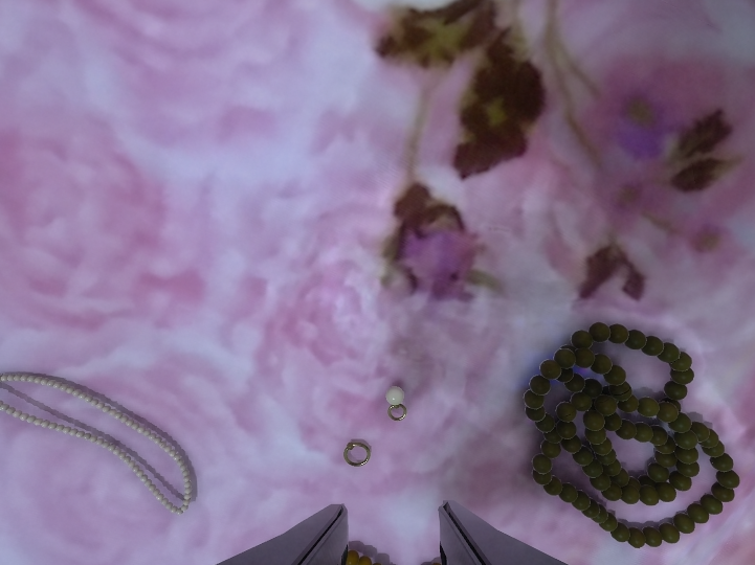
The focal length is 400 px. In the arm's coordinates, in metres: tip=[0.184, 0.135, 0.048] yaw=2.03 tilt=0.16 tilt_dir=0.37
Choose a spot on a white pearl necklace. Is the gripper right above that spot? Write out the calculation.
White pearl necklace: at (156, 439)
Spot straight below the gripper: (400, 418)
Error right in the image ≈ -0.113 m
Error up in the image ≈ -0.012 m
Image right, in the arm's axes = (cos(yaw), sin(yaw)) = (cos(2.03), sin(2.03)) = (-0.443, 0.896)
Image up, in the arm's axes = (-sin(yaw), cos(yaw)) = (-0.896, -0.443)
Move = error right × image right + error up × image up = -0.113 × (-0.443, 0.896) + (-0.012) × (-0.896, -0.443) = (0.061, -0.096) m
Target = tip + move = (0.184, 0.135) + (0.061, -0.096) = (0.245, 0.039) m
Length of the move = √(0.061² + (-0.096)²) = 0.114 m
Lined up (within 0.02 m)? 0.114 ≥ 0.02, so no
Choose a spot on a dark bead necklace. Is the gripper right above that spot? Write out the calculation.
Dark bead necklace: at (678, 454)
Spot straight below the gripper: (400, 418)
Error right in the image ≈ 0.121 m
Error up in the image ≈ -0.012 m
Image right, in the arm's axes = (cos(yaw), sin(yaw)) = (cos(2.03), sin(2.03)) = (-0.443, 0.896)
Image up, in the arm's axes = (-sin(yaw), cos(yaw)) = (-0.896, -0.443)
Move = error right × image right + error up × image up = 0.121 × (-0.443, 0.896) + (-0.012) × (-0.896, -0.443) = (-0.043, 0.114) m
Target = tip + move = (0.184, 0.135) + (-0.043, 0.114) = (0.141, 0.249) m
Length of the move = √((-0.043)² + 0.114²) = 0.122 m
Lined up (within 0.02 m)? 0.122 ≥ 0.02, so no
